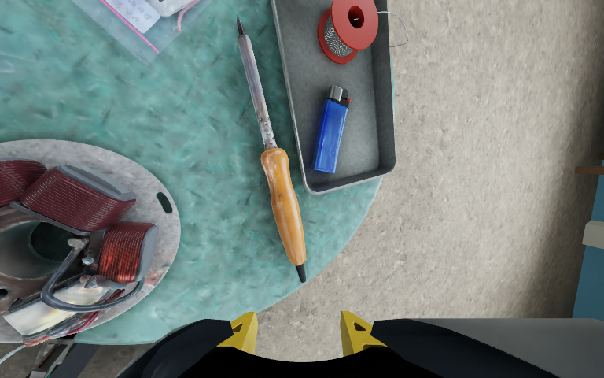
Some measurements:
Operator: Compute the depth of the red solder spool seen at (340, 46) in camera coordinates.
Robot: In camera coordinates, the red solder spool seen at (340, 46) has a depth of 15.9cm.
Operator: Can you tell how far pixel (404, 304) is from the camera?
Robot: Along the camera's viewing axis, pixel (404, 304) is 102.5cm out.
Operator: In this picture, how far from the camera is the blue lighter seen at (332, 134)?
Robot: Relative to the camera, the blue lighter seen at (332, 134) sits at a depth of 17.2cm.
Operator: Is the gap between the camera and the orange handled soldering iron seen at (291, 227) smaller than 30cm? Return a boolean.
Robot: true
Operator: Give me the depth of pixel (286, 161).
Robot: Pixel (286, 161) is at a depth of 15.2cm.
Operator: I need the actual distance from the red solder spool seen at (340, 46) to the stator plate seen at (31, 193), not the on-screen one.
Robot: From the red solder spool seen at (340, 46) to the stator plate seen at (31, 193) it is 22.4cm.
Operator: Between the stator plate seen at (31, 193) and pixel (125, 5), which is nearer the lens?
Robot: Of the two, pixel (125, 5) and the stator plate seen at (31, 193), the one nearest the camera is the stator plate seen at (31, 193).
